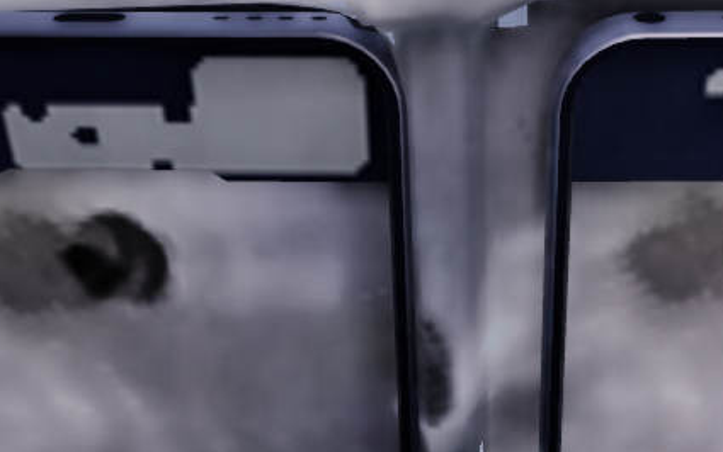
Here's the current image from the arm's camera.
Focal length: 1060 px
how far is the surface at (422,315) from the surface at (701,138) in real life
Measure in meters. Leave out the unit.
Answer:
0.043
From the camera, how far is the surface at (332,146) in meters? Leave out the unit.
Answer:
0.134
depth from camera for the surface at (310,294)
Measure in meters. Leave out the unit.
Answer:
0.151
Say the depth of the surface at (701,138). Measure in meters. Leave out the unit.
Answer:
0.126
